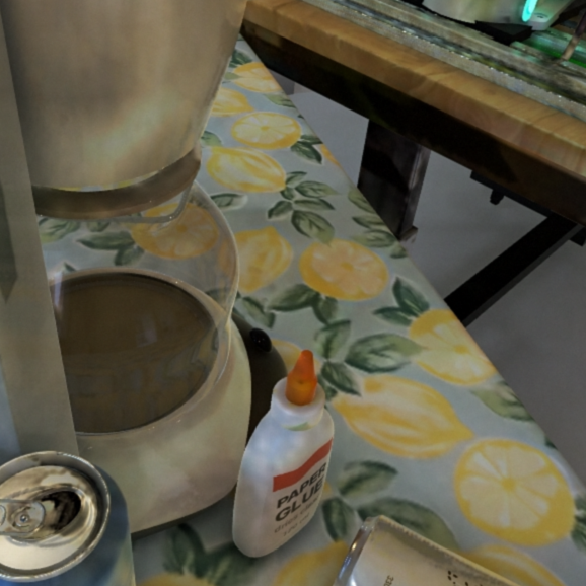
distance to point column 428, row 313 minus distance to the white glue bottle @ column 260, row 512: 20.2 centimeters
distance to point column 483, row 424 minus distance to point column 313, row 416: 15.6 centimeters
distance to point column 426, row 237 minus distance to point column 233, row 92: 111.3 centimeters
